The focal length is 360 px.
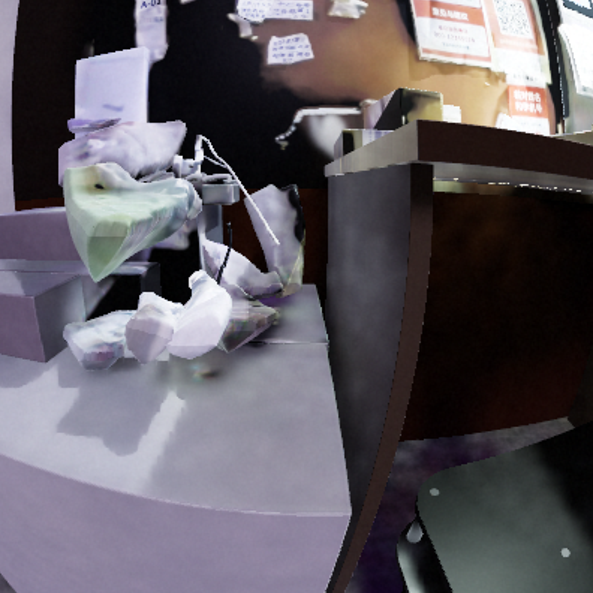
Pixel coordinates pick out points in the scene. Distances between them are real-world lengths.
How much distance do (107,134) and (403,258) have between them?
61.5 cm

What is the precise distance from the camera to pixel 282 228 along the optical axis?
63.9cm

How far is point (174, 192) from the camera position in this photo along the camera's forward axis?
0.457 m

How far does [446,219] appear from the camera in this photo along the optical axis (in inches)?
32.24

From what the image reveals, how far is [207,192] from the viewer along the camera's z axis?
500 millimetres

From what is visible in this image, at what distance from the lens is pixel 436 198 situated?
2.634 feet

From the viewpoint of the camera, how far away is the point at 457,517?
0.344m

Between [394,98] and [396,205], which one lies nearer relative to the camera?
[396,205]

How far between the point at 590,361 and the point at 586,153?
1112 millimetres

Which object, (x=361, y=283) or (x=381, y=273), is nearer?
(x=381, y=273)

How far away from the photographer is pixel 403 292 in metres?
0.269

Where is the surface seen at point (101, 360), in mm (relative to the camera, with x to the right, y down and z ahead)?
(-221, 79, 373)

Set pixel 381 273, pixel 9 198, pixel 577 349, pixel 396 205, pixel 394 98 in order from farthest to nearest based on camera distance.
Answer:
pixel 577 349, pixel 9 198, pixel 394 98, pixel 381 273, pixel 396 205

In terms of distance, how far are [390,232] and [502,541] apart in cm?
35.8

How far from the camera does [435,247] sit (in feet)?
2.757

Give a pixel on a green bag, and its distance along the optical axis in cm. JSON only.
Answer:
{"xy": [128, 228], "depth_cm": 32.7}

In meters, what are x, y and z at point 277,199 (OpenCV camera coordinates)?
(-0.032, -0.176, 0.651)

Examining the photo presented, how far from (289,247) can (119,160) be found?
0.357 meters
